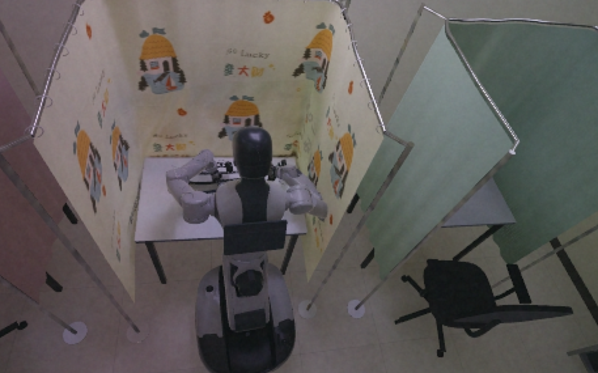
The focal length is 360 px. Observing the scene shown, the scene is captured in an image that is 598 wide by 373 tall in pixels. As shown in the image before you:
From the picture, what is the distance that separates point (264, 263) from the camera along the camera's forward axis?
196.3 centimetres

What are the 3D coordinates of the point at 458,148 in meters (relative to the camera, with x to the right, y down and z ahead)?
(0.724, -0.171, 1.610)

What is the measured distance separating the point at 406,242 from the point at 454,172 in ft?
1.987

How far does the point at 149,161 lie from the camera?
2.322 meters

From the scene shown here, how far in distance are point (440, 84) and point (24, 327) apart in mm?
2881

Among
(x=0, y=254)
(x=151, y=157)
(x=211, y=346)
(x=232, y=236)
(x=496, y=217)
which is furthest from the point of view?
(x=496, y=217)

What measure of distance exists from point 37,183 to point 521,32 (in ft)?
9.225

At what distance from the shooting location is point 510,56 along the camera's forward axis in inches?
82.23

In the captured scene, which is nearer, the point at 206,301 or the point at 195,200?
the point at 195,200

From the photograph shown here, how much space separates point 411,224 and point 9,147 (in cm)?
181.1

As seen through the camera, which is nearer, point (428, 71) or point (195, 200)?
point (195, 200)

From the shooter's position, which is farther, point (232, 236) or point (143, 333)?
point (143, 333)

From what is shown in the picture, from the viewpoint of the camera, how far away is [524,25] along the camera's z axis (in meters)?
1.922

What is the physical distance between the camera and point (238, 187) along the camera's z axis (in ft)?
4.980

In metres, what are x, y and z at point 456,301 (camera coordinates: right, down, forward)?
(1.061, 0.779, 2.396)

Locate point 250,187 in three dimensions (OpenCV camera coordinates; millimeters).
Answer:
(-202, 6, 1498)

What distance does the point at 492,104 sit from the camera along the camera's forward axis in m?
1.395

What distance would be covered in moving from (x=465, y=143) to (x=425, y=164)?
1.038ft

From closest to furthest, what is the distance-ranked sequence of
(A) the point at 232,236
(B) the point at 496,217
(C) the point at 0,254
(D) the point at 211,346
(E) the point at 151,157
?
1. (A) the point at 232,236
2. (C) the point at 0,254
3. (D) the point at 211,346
4. (E) the point at 151,157
5. (B) the point at 496,217

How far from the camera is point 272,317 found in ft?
7.396

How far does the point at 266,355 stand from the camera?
224.2cm

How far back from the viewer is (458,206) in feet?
4.965

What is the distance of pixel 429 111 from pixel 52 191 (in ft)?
7.417
